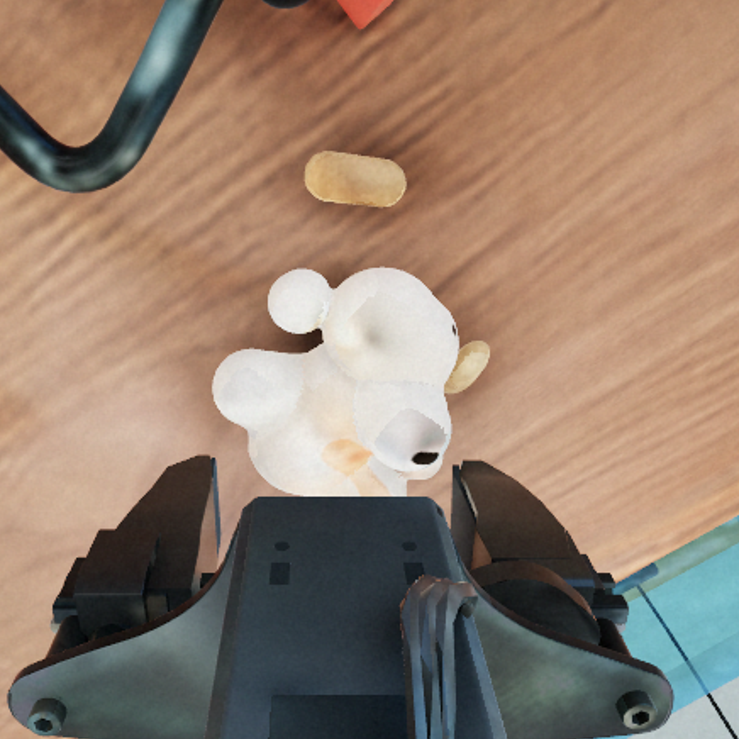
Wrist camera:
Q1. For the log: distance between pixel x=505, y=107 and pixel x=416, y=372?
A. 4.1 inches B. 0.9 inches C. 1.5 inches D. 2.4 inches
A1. D

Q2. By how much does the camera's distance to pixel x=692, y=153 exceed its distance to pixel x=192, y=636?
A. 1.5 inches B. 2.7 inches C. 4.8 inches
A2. B

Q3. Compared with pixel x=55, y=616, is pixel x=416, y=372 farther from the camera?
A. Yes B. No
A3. A

